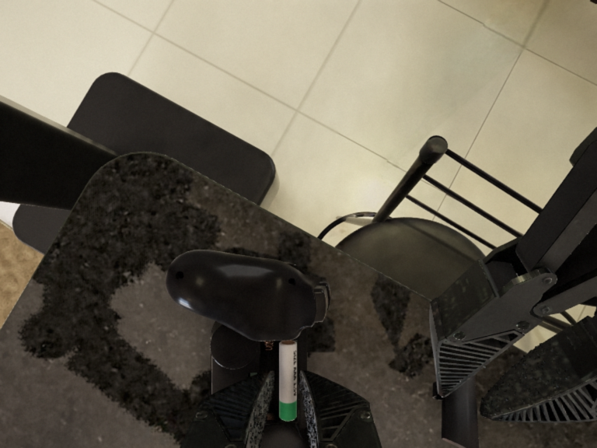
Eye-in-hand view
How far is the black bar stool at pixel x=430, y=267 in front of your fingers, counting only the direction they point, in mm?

Around 352 millimetres.

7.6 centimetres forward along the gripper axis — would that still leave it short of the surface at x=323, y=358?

Nope.

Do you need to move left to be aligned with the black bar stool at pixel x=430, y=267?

Nope.

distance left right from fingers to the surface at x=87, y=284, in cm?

Left: 14.2 centimetres.

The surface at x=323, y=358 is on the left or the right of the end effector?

Right.

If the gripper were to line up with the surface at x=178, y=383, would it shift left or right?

Left.

